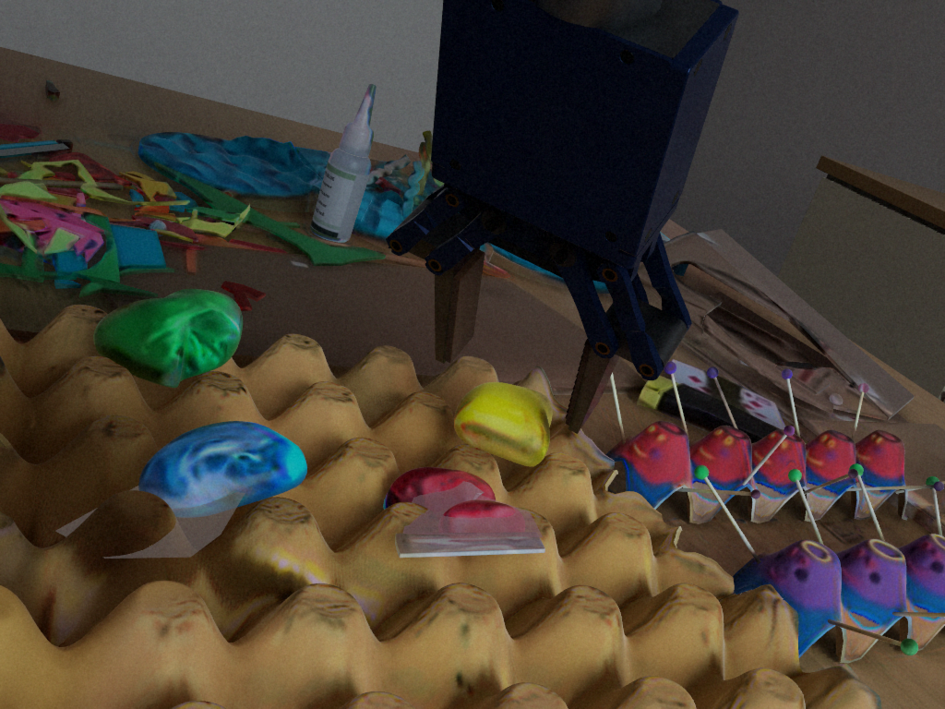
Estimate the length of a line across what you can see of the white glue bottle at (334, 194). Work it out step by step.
True size ≈ 3.2 cm
Edge pixels: (320, 190), (360, 202)
Size in the image = √((360 − 320)² + (202 − 190)²) = 42 px
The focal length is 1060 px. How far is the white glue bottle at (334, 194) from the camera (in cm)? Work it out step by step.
Distance from the camera = focal length × true size / size in the image = 1060 × 3.2 / 42 = 80.8 cm
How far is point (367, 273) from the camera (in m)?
0.759
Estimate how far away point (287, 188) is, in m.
0.885
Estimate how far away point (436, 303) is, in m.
0.440
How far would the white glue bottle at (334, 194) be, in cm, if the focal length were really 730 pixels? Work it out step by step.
Distance from the camera = focal length × true size / size in the image = 730 × 3.2 / 42 = 55.6 cm
